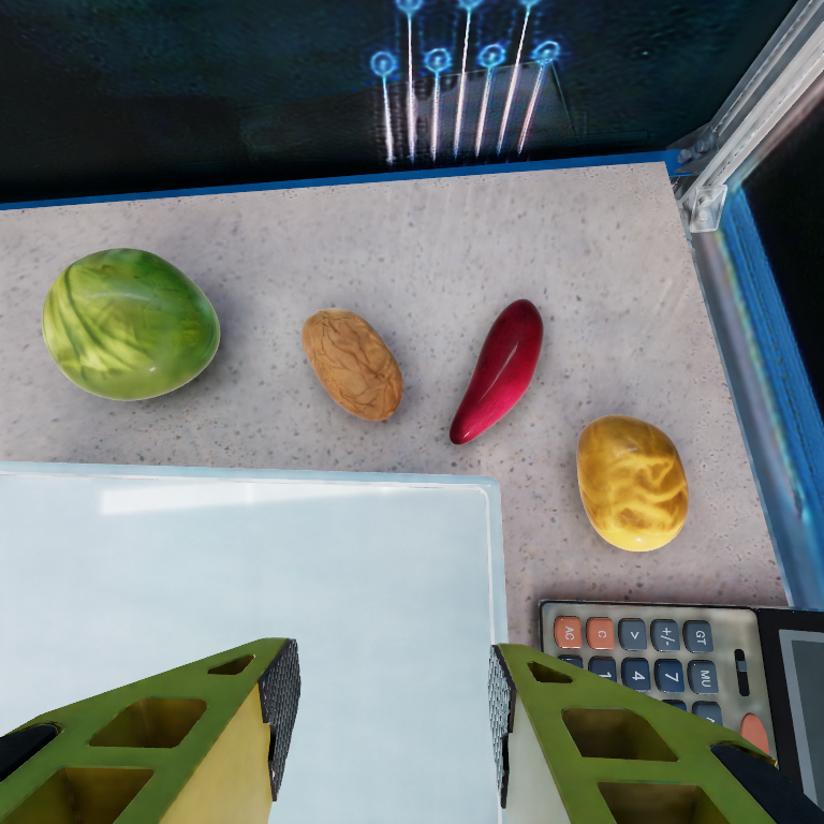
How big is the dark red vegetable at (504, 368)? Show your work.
True span: about 10.2 cm
Endpoints: (477, 436), (531, 302)
Apparent span = sqrt((531 - 477)^2 + (436 - 302)^2) = 144 px
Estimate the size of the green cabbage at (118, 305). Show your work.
True span: about 9.3 cm
Endpoints: (92, 253), (163, 393)
Apparent span = sqrt((163 - 92)^2 + (393 - 253)^2) = 157 px
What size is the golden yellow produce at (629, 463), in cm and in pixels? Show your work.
True span: about 8.4 cm
Endpoints: (621, 414), (644, 551)
Apparent span = sqrt((644 - 621)^2 + (551 - 414)^2) = 139 px
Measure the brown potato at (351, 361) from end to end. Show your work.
True span: about 8.7 cm
Endpoints: (316, 312), (390, 415)
Apparent span = sqrt((390 - 316)^2 + (415 - 312)^2) = 127 px
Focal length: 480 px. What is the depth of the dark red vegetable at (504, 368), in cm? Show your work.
Depth = focal length * true span / apparent span = 480 * 10.2 / 144 = 34.0 cm
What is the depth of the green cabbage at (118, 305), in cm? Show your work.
Depth = focal length * true span / apparent span = 480 * 9.3 / 157 = 28.4 cm
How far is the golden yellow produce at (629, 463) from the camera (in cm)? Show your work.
Depth = focal length * true span / apparent span = 480 * 8.4 / 139 = 29.0 cm
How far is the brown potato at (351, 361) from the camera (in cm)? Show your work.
Depth = focal length * true span / apparent span = 480 * 8.7 / 127 = 32.9 cm
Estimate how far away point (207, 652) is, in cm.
21.5
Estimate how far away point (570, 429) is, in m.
0.34
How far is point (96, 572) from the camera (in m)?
0.23
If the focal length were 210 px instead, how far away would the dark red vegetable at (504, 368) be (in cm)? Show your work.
Depth = focal length * true span / apparent span = 210 * 10.2 / 144 = 14.9 cm
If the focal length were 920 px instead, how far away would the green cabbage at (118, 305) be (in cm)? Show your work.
Depth = focal length * true span / apparent span = 920 * 9.3 / 157 = 54.5 cm
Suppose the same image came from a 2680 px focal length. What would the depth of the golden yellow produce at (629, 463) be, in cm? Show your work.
Depth = focal length * true span / apparent span = 2680 * 8.4 / 139 = 162.0 cm
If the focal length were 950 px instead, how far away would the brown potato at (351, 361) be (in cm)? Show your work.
Depth = focal length * true span / apparent span = 950 * 8.7 / 127 = 65.1 cm
